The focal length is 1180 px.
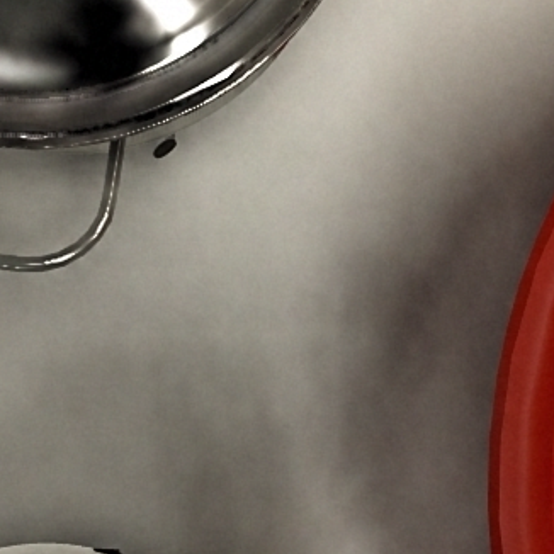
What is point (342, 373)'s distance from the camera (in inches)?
8.02

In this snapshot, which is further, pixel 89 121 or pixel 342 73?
pixel 342 73

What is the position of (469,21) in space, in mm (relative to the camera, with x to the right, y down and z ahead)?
(34, -45, 208)

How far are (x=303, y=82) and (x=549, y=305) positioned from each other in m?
0.075

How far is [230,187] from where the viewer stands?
20.6 cm

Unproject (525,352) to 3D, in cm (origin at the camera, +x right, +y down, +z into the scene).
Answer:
(3.1, 0.9, 14.8)

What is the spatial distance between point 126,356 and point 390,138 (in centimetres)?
5.9

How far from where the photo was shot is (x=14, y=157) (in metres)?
0.205

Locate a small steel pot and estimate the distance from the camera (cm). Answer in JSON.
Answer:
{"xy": [170, 119], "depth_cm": 16.6}

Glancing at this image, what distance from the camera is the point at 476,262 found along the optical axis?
0.673 feet

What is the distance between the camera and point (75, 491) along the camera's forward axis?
20.2 centimetres

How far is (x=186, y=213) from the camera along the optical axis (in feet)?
0.673

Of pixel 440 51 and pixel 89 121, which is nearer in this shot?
pixel 89 121

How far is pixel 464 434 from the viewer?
203 millimetres

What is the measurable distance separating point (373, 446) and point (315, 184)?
46 mm

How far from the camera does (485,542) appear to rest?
0.202 metres

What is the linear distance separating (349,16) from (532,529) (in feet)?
0.327
